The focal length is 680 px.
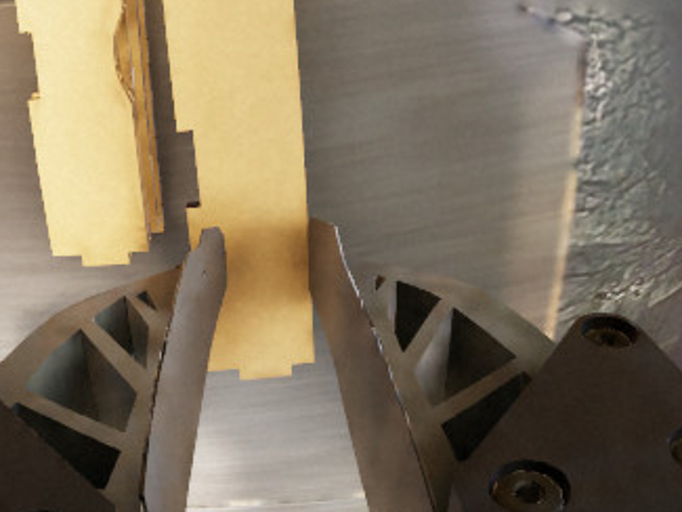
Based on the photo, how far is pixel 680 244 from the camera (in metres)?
0.194

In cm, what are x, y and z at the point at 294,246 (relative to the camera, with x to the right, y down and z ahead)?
(-0.8, -0.2, 12.5)

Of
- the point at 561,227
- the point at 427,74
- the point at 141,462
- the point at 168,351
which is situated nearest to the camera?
the point at 141,462

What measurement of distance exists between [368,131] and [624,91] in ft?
0.234

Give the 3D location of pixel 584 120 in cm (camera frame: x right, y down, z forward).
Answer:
(6.5, -3.4, 17.1)

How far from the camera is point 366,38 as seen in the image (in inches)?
6.03

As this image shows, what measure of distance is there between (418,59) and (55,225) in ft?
0.301

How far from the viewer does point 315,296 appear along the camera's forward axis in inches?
4.86

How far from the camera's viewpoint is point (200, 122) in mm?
113

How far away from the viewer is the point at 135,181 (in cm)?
13.6

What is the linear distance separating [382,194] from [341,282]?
73mm

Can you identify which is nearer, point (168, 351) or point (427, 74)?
point (168, 351)

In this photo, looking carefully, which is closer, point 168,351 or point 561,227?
point 168,351

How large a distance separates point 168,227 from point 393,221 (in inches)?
2.22

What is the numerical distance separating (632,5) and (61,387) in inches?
6.29

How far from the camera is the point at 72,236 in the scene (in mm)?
139

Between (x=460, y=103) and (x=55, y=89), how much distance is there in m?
0.095

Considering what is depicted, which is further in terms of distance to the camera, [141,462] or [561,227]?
[561,227]

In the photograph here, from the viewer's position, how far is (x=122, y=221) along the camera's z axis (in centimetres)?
13.9

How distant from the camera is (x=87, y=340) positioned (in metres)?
0.080

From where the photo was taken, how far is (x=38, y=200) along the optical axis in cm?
15.7

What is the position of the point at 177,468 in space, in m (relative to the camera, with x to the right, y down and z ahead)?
(-0.019, 0.027, 0.080)

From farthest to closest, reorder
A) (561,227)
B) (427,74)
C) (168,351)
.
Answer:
(561,227)
(427,74)
(168,351)
